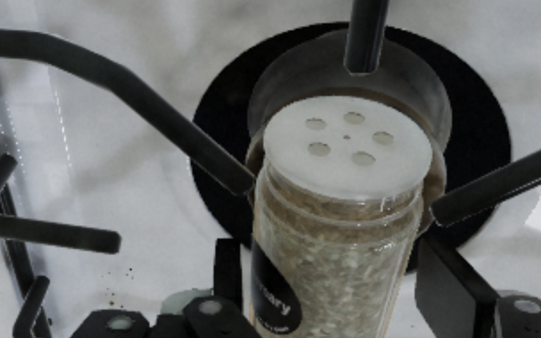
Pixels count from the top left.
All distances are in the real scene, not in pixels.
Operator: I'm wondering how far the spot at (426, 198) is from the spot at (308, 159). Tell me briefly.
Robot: roughly 2.3 inches
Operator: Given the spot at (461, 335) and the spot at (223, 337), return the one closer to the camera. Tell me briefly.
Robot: The spot at (223, 337) sits closer.
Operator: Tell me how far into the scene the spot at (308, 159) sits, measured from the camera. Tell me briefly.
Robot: Roughly 5.1 inches.
